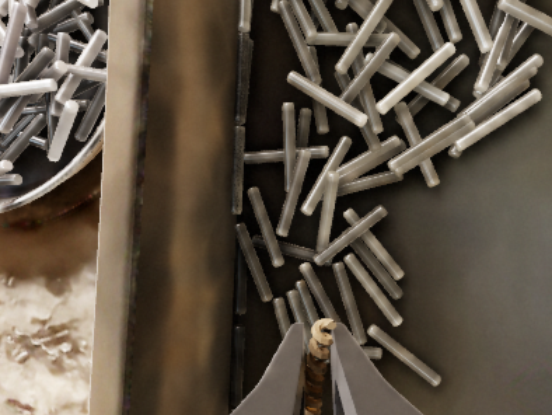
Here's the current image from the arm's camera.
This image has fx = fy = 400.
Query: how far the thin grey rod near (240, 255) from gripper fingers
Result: approximately 0.159 meters
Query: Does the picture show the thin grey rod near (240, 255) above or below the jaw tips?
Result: above
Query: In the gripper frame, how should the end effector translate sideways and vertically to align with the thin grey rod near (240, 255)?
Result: left 0.046 meters and down 0.060 meters
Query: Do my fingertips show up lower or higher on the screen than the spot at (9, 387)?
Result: higher
